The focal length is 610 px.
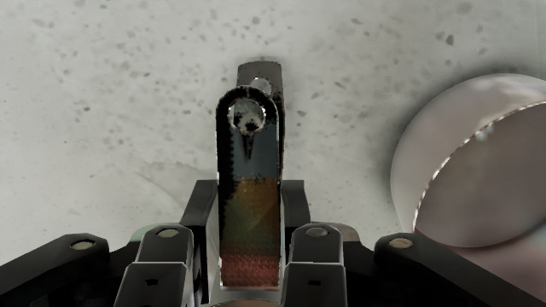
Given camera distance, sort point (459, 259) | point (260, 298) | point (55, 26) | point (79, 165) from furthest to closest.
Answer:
point (79, 165) → point (55, 26) → point (260, 298) → point (459, 259)

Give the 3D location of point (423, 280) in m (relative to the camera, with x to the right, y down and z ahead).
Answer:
(0.031, 0.026, 0.124)

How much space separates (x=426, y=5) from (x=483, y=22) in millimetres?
22

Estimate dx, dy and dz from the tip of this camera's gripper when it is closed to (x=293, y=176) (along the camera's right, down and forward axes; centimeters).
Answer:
(1.5, -0.9, 5.5)

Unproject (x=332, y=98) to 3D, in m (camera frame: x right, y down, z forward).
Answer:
(0.022, -0.021, 0.229)

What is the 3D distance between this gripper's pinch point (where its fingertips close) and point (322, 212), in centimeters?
6.8

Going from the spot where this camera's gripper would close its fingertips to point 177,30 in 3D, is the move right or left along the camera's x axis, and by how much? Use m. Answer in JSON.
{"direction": "left", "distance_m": 0.027}

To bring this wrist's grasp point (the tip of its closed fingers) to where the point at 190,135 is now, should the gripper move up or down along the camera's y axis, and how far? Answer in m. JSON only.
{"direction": "up", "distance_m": 0.025}

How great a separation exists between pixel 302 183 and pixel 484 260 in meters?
0.114

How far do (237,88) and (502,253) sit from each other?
0.499 ft

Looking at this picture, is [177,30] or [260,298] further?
[177,30]

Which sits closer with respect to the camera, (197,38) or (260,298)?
(260,298)

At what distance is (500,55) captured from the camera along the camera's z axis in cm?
22.6

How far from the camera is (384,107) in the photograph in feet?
0.761

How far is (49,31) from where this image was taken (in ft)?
0.701

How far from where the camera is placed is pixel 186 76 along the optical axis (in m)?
0.223

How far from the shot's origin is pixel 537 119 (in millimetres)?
236

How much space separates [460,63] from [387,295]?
122 mm

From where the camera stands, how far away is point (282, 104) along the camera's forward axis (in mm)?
221

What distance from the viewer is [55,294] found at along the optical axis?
139 millimetres

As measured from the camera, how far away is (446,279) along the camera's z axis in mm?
120

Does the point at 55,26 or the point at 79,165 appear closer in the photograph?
the point at 55,26

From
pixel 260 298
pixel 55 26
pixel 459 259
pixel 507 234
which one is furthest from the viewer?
pixel 507 234

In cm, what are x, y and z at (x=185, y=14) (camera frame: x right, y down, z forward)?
(-3.1, -4.9, 21.4)

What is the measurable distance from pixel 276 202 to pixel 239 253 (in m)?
0.020

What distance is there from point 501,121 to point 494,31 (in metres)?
0.035

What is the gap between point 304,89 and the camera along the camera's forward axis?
0.227 meters
